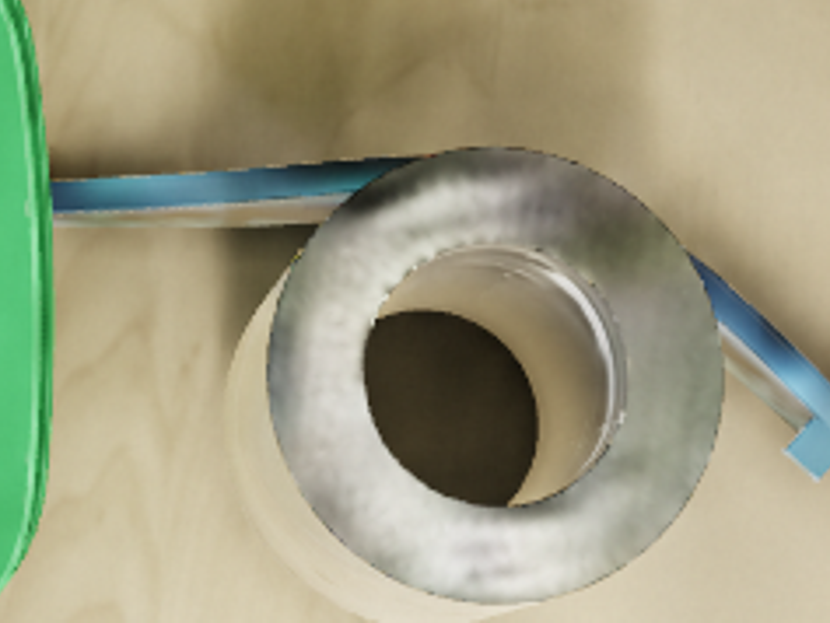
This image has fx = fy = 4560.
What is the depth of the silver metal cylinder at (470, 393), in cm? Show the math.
Physical span ≈ 10.7 cm
Edge pixels: (396, 168), (540, 601)
Span in the image = √((540 − 396)² + (601 − 168)²) = 456 px
Depth = focal length × physical span / span in the image = 4560 × 10.7 / 456 = 107.0 cm
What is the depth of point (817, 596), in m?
1.217
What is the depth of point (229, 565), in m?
1.211
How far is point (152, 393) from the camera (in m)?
1.217
